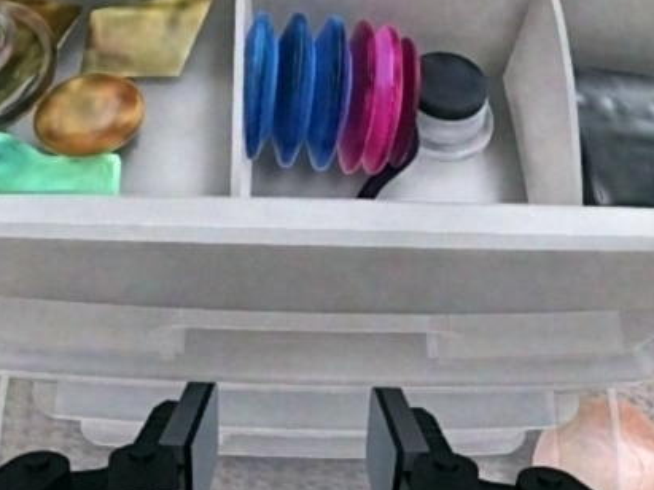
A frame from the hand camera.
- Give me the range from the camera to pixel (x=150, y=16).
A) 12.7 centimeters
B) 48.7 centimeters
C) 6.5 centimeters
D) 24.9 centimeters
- A
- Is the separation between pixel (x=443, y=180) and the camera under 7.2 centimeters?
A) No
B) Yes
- A
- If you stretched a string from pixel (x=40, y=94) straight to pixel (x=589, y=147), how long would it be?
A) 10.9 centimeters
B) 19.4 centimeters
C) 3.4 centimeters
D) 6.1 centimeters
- A
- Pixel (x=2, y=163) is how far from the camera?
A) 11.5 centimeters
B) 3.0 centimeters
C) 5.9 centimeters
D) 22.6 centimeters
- A
